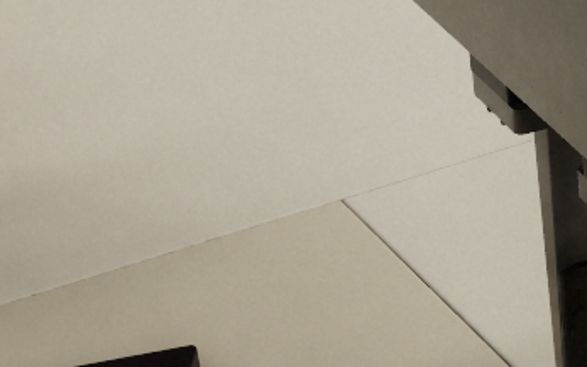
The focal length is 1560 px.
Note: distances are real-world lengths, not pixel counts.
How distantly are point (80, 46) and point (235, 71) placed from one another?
0.097 metres

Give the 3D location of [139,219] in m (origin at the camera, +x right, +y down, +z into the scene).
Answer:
(-0.058, 0.013, 0.583)

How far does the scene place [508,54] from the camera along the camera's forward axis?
328mm

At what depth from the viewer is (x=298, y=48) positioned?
2.332ft

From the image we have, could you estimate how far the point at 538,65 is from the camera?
312 millimetres

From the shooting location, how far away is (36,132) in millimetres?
667

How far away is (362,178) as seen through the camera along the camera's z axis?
1.928 feet

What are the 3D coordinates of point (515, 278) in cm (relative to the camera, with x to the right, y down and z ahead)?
(7.2, 3.1, 51.0)

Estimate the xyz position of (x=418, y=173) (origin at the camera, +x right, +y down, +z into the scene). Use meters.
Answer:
(0.047, -0.004, 0.585)

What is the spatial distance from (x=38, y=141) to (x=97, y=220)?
0.284 ft

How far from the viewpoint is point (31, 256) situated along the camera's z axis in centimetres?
56.8

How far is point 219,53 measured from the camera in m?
0.719

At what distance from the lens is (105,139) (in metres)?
0.651

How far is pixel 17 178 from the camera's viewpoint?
62.9 centimetres
